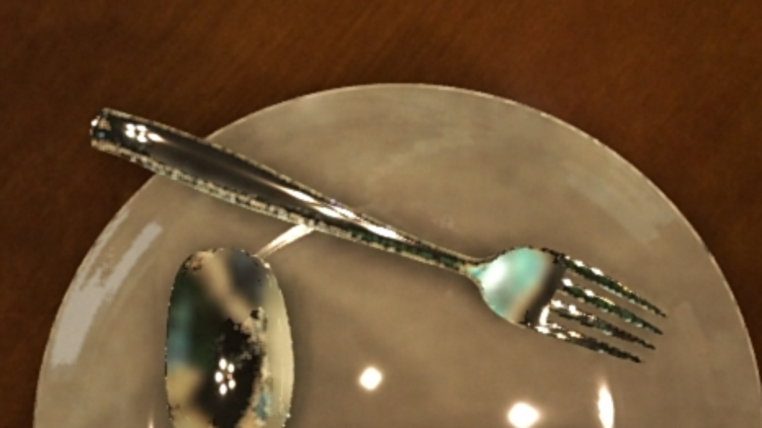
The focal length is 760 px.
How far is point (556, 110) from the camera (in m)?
0.250
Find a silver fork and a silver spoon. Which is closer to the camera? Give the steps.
Silver fork: at (174, 157), depth ~ 21.7 cm
Silver spoon: at (246, 356), depth ~ 24.7 cm
Depths: 21.7 < 24.7
Answer: silver fork
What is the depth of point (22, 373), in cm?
25.4
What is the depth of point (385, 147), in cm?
23.6
